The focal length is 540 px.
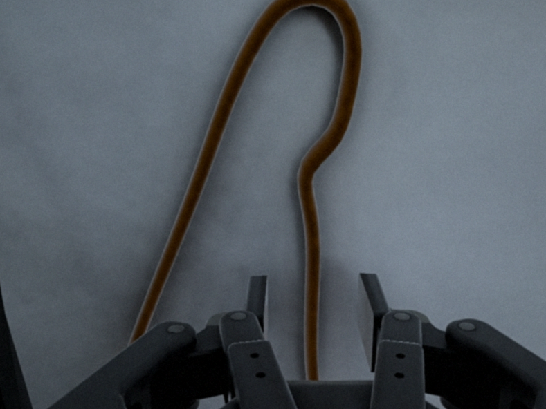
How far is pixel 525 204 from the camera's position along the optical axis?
221 millimetres

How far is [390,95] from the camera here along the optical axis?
202 millimetres

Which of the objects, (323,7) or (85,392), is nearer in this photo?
(85,392)

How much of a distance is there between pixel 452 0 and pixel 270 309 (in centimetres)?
14.7

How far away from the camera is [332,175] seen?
0.711 feet

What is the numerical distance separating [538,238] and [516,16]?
93mm

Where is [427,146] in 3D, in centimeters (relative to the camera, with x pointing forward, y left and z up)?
(21.1, -6.0, 2.3)

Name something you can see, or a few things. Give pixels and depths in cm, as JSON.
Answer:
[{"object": "brown clothes hanger", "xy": [255, 38], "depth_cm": 18.2}]

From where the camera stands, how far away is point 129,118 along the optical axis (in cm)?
20.8

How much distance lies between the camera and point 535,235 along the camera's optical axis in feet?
0.745

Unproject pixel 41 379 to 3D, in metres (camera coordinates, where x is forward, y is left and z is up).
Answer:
(0.267, 0.113, -0.086)

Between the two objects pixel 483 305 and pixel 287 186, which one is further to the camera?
pixel 483 305

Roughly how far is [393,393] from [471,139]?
4.79 inches

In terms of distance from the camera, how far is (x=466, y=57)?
0.195 metres

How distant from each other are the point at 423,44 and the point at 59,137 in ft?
0.465

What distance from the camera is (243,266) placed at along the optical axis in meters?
0.236

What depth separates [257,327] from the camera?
0.160 m

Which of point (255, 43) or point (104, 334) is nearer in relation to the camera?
point (255, 43)
